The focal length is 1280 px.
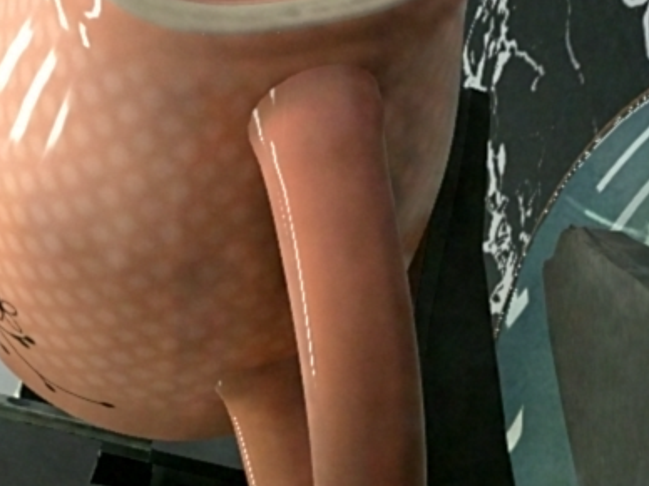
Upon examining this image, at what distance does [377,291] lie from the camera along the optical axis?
14.6 cm

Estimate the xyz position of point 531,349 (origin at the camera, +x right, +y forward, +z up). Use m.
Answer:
(0.070, 0.446, -0.036)

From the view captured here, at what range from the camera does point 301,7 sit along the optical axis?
13.6cm

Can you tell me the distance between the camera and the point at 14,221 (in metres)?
0.171

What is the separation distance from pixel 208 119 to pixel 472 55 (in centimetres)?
54.2

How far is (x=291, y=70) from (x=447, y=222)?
7.4 cm

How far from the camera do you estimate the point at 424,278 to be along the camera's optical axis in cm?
20.9

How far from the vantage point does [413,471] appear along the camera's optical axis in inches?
6.17

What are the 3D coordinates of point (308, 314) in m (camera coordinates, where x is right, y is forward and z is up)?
(-0.002, 0.147, -0.008)

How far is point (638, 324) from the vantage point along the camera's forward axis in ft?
0.415

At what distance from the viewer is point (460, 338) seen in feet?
0.691

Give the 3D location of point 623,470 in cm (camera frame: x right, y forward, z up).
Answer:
(2.9, 13.2, -2.2)

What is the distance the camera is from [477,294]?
210mm

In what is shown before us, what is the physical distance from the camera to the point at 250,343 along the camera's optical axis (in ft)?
0.606
